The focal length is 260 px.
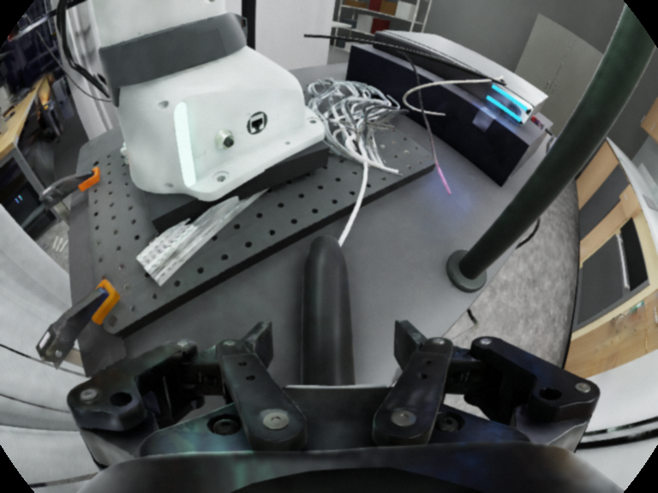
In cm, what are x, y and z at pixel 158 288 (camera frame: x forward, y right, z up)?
(20.2, -15.2, -3.7)

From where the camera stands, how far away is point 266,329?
0.124 metres

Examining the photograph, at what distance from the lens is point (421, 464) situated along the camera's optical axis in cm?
1.2

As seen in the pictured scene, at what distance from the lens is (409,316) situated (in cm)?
23.2

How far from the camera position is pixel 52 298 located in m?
0.567

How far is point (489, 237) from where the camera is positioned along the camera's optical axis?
0.674ft

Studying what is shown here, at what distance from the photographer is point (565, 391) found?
4.0 centimetres

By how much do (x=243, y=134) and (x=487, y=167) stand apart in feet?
1.222

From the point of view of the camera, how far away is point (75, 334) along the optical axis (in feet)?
0.495

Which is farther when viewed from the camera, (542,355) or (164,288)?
(542,355)

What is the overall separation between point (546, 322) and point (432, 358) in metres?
1.940

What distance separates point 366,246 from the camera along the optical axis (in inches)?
10.66

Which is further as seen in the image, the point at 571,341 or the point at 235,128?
the point at 571,341

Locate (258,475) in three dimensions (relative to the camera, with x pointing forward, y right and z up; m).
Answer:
(0.011, -0.004, -0.014)

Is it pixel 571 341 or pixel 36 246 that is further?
pixel 571 341

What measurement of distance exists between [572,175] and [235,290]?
28.6 cm

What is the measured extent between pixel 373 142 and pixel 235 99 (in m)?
0.197
